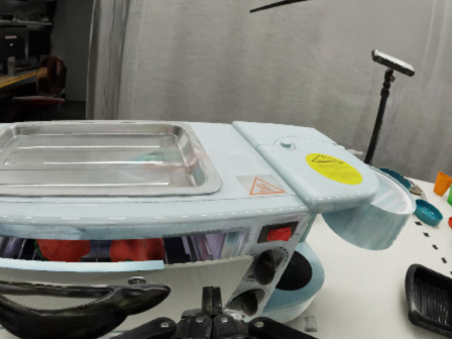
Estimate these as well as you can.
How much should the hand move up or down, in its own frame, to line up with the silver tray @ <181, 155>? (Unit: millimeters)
102 mm up.
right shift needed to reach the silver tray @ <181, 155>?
No.
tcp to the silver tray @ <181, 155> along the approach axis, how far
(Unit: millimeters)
~83 mm.
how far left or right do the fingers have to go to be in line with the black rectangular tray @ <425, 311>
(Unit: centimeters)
37.9 cm to the right.
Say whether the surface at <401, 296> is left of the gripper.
No.
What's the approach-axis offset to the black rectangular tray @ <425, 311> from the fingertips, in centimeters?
~10.2 cm.
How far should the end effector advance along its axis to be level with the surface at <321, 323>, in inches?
~4.5 in.
